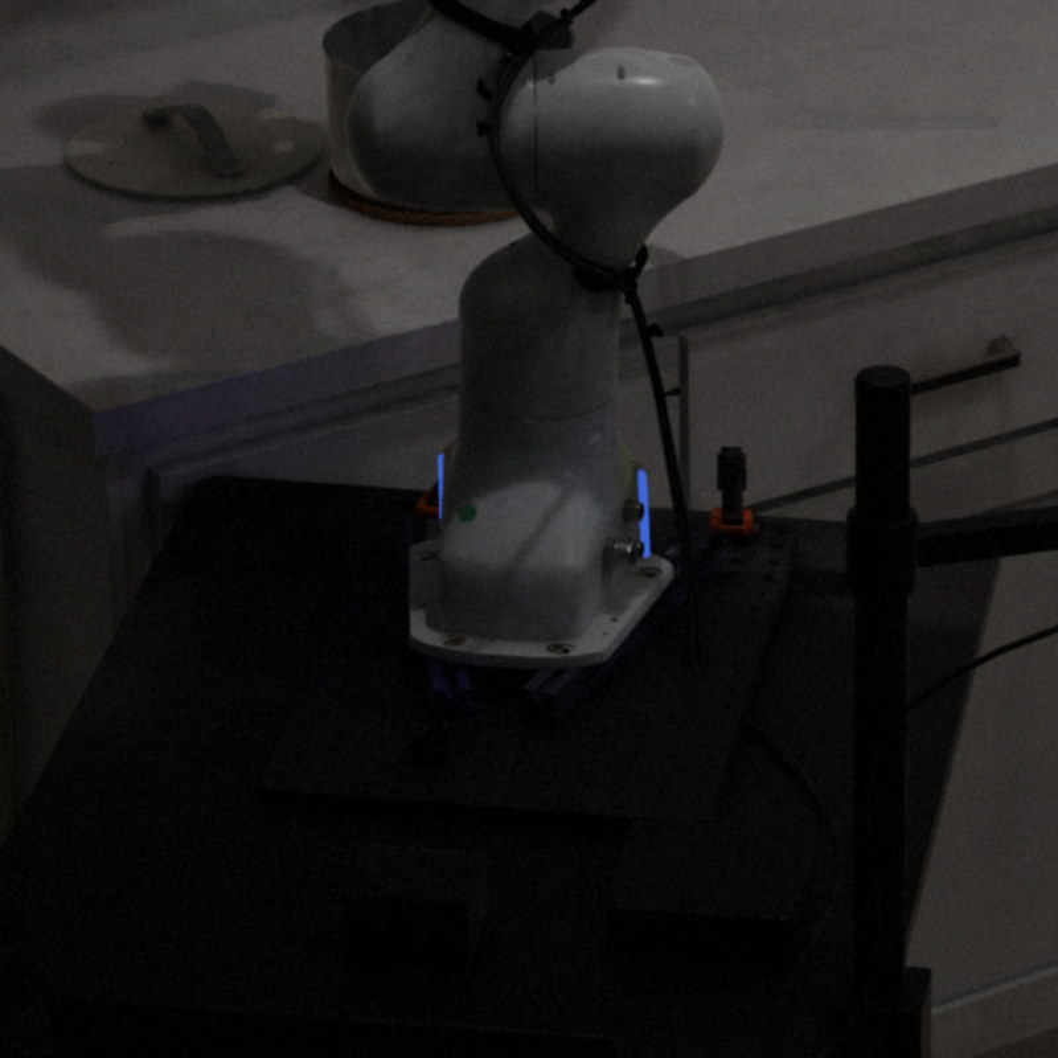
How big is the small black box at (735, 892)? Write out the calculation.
Physical size: about 12.7 cm
Edges: (612, 884), (809, 898)
Size in pixels = sqrt((809 - 612)^2 + (898 - 884)^2) = 197 px
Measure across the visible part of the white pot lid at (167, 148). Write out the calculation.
Physical size: about 20.3 cm
Edges: (66, 148), (319, 148)
Size in pixels = 319 - 66 = 253 px
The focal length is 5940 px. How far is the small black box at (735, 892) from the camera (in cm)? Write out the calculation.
Depth = focal length * physical size / size in pixels = 5940 * 12.7 / 197 = 382.9 cm
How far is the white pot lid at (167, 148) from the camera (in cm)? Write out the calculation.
Depth = focal length * physical size / size in pixels = 5940 * 20.3 / 253 = 476.6 cm
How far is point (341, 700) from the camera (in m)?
4.053
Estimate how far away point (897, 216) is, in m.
4.674
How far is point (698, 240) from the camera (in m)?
4.598
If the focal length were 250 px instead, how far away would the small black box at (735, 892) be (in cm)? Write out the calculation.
Depth = focal length * physical size / size in pixels = 250 * 12.7 / 197 = 16.1 cm
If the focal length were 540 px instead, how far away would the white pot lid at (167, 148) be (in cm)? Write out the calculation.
Depth = focal length * physical size / size in pixels = 540 * 20.3 / 253 = 43.3 cm
